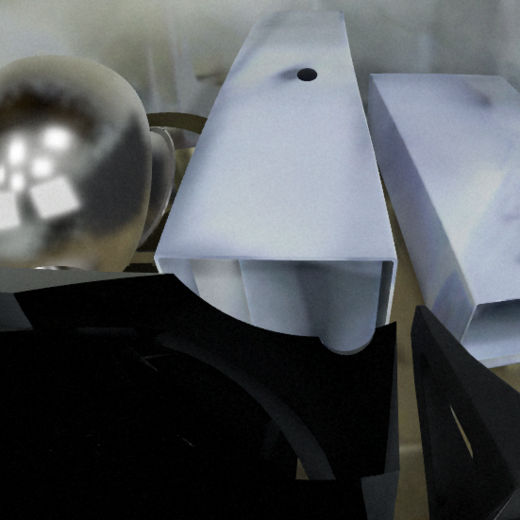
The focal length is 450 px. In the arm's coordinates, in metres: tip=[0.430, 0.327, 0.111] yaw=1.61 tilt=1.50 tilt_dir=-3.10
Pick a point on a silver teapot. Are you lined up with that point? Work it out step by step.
Silver teapot: at (94, 134)
Where the gripper would land, going straight down: (297, 402)
Error right in the picture ≈ -0.081 m
Error up in the picture ≈ 0.060 m
Picture right, in the arm's axes = (cos(yaw), sin(yaw)) = (cos(1.61), sin(1.61)) = (-0.039, 0.999)
Picture up, in the arm's axes = (-sin(yaw), cos(yaw)) = (-0.999, -0.039)
Move = error right * picture right + error up * picture up = -0.081 * (-0.039, 0.999) + 0.060 * (-0.999, -0.039) = (-0.057, -0.083) m
Target = tip + move = (0.430, 0.327) + (-0.057, -0.083) = (0.373, 0.244) m
Length of the move = sqrt((-0.057)^2 + (-0.083)^2) = 0.101 m
Lined up (within 0.02 m)? 0.101 >= 0.02, so no
